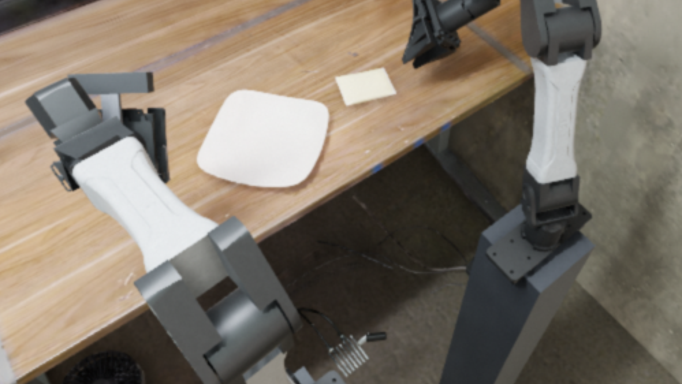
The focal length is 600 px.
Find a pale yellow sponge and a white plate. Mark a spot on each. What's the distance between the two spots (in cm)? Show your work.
Pale yellow sponge: pixel (380, 84), depth ≈ 122.8 cm
White plate: pixel (286, 146), depth ≈ 112.4 cm
Gap in the image plane ≈ 21.0 cm
Depth gap = 122.8 − 112.4 = 10.4 cm
Straight-line distance = √(gap in the image plane² + depth gap²) = √(21.0² + 10.4²) = 23.4 cm
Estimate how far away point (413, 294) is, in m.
1.887
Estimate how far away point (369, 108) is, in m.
1.204
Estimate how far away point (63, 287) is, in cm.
93.5
